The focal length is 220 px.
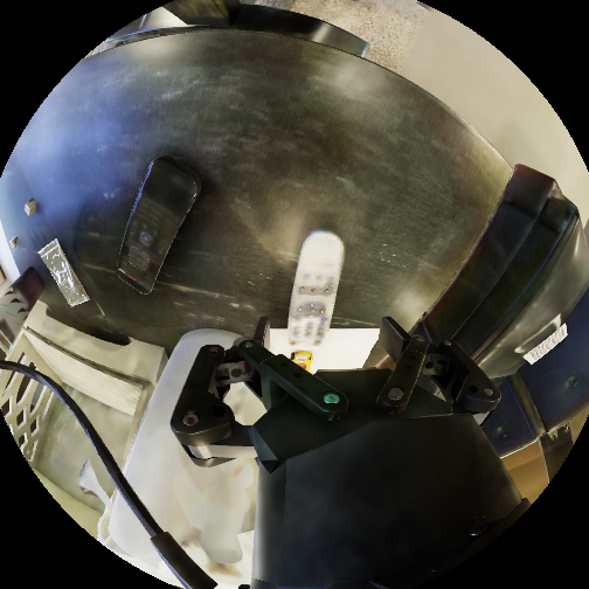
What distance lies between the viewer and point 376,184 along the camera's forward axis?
16.1 cm

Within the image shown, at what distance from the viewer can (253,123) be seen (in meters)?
0.129

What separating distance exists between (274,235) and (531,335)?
793 mm

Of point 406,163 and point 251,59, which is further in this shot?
point 406,163

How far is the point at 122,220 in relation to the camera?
173 mm

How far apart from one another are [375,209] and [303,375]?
160mm

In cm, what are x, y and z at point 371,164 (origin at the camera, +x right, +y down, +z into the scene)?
(6.3, -10.7, 15.0)

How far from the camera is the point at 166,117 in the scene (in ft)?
0.377

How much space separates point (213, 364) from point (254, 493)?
16.7 centimetres

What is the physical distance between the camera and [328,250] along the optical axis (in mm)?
178

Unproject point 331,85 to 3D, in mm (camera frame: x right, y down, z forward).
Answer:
(27, -154, 108)

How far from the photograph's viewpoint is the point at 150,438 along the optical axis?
0.151 meters

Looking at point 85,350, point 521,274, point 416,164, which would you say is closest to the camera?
point 416,164

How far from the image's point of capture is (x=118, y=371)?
26.9 centimetres

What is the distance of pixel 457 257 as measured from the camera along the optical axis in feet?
0.681

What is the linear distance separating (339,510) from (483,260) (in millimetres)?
690
